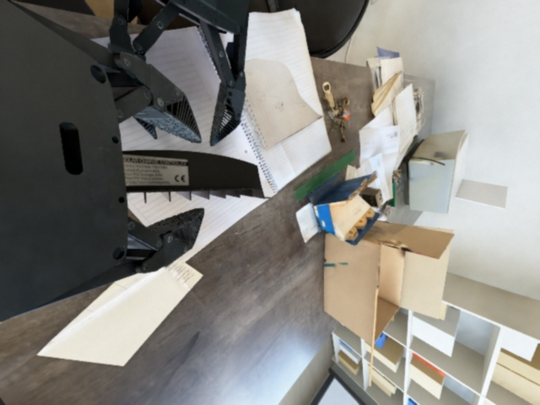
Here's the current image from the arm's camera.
(1) Determine whether the white papers seen at (373, 140) is located at a distance greater than 0.9 m from the camera.
Solution: no
(2) Determine whether the point at (389, 184) is located at a distance greater than 2 m from the camera.
Solution: no
(3) Determine whether the index cards seen at (348, 217) is located at a distance greater than 0.2 m from the camera.
Solution: yes
(4) Determine whether the beige spiral notepad seen at (272, 115) is located at a distance greater than 0.2 m from the camera.
Solution: yes
(5) Determine whether the cardboard box seen at (365, 295) is located at a distance greater than 0.3 m from the camera.
Solution: yes
(6) Determine whether the cream paper slip seen at (99, 331) is located at a distance greater than 0.18 m from the camera.
Solution: yes
(7) Report the point-to-point distance between the cream paper slip seen at (99, 331) and the blue card file box seen at (337, 185). I need it in meters. Tell me briefly.
Solution: It's about 0.565 m.
(8) How far would I have to move to get from the point at (205, 175) to the pale grey box seen at (418, 175) in a straight line in meters? Tell me briefly.
Solution: Around 0.980 m.
